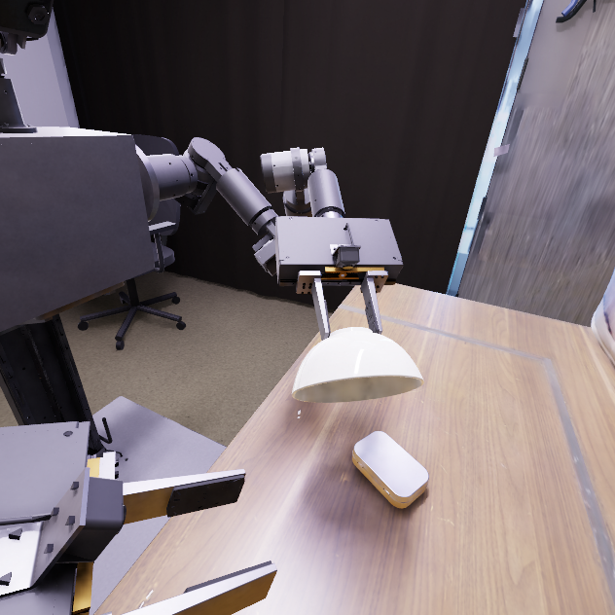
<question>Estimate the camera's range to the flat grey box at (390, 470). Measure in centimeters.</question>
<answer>The flat grey box at (390, 470) is at a depth of 44.7 centimeters.</answer>
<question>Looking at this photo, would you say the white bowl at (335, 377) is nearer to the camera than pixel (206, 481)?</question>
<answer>no</answer>
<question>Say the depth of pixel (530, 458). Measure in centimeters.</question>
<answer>Pixel (530, 458) is at a depth of 49.9 centimeters.</answer>
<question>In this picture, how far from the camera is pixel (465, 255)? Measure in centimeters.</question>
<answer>Pixel (465, 255) is at a depth of 207.4 centimeters.</answer>
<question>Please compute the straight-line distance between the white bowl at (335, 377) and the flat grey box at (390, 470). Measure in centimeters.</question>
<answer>The straight-line distance between the white bowl at (335, 377) and the flat grey box at (390, 470) is 21.0 centimeters.</answer>
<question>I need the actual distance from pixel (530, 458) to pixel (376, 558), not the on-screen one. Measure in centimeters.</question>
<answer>The vector from pixel (530, 458) to pixel (376, 558) has a length of 28.1 centimeters.</answer>
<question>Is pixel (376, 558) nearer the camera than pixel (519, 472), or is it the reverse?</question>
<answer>Looking at pixel (376, 558) and pixel (519, 472), the camera sits closer to pixel (376, 558).</answer>
